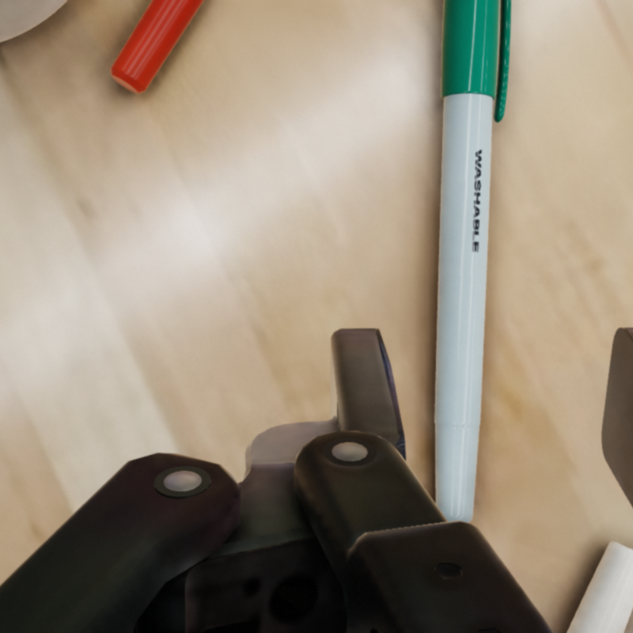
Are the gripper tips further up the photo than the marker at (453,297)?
no

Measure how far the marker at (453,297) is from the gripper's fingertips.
~7 cm

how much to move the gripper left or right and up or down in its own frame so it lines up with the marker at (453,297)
right: 1 cm, down: 1 cm

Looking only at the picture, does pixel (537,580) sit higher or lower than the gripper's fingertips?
lower

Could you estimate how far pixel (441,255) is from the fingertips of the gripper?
~7 cm

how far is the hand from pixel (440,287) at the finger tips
~7 cm

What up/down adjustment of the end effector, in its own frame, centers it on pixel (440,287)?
down: 1 cm

